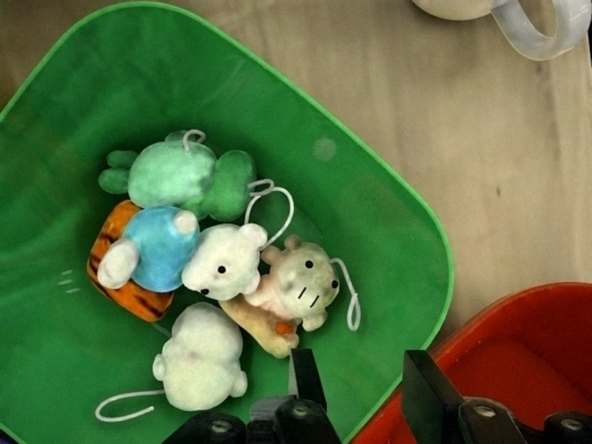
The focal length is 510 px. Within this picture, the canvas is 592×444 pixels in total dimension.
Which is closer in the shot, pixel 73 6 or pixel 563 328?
pixel 563 328

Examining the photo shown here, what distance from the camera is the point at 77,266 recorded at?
28.4cm

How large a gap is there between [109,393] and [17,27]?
208mm

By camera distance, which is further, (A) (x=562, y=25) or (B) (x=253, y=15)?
(B) (x=253, y=15)

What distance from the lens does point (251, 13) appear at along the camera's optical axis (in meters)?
0.275

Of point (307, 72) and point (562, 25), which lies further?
point (307, 72)

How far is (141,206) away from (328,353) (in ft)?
0.393

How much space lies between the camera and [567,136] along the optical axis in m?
0.275

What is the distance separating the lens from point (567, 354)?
10.75 inches

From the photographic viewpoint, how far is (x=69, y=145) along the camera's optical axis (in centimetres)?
24.2

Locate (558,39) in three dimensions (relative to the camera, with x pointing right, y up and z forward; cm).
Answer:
(10.4, 7.2, 20.1)

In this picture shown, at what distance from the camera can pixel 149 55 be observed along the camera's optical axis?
227 mm

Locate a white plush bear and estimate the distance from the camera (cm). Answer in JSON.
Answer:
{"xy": [193, 364], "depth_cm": 25.4}

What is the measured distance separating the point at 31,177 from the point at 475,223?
231 mm

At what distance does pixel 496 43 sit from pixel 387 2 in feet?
0.203

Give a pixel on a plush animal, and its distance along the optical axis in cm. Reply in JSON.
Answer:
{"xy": [301, 280], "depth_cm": 24.1}

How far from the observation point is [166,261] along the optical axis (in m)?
0.223

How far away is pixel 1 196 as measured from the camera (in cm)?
23.3

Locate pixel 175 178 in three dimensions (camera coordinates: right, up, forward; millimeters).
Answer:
(-58, 21, 242)
